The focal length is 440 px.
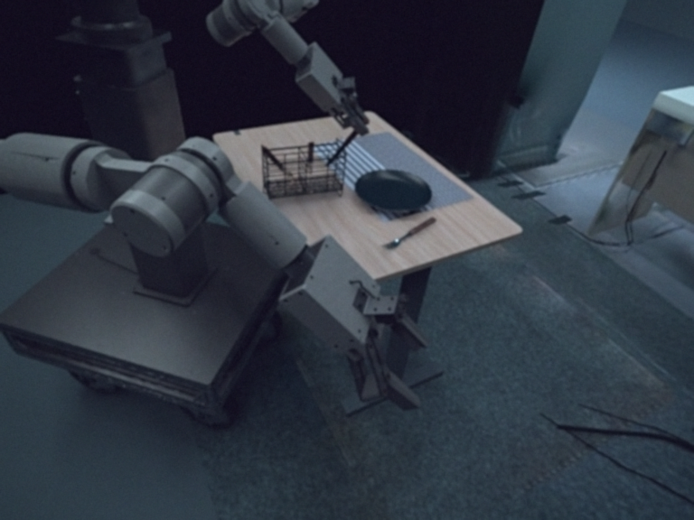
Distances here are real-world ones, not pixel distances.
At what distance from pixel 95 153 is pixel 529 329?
1726 mm

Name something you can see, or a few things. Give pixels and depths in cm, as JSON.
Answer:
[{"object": "black wire utensil holder", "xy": [286, 162], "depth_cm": 106.0}, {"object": "black round plate", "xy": [409, 194], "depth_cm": 121.1}]

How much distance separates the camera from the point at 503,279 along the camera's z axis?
199.9cm

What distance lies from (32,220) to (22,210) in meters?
0.115

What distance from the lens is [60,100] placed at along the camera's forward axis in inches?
79.92

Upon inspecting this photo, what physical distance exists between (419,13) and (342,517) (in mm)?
2372

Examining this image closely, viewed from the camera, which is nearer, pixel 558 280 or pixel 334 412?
pixel 334 412

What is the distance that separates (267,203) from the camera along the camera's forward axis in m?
0.435

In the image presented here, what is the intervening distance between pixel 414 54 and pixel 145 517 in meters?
2.468

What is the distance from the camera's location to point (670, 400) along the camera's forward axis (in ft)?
5.154

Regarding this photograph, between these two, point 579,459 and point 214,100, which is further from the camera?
point 214,100

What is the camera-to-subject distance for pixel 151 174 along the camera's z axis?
1.217 ft

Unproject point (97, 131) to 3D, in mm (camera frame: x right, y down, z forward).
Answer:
(-519, -268, 916)

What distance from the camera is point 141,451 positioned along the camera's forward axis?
4.282 ft

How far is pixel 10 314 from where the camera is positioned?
1.136 meters

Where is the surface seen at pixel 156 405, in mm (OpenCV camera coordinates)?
(-613, 470, 1419)

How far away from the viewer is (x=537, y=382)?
1589 millimetres

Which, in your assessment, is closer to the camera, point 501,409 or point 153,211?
point 153,211
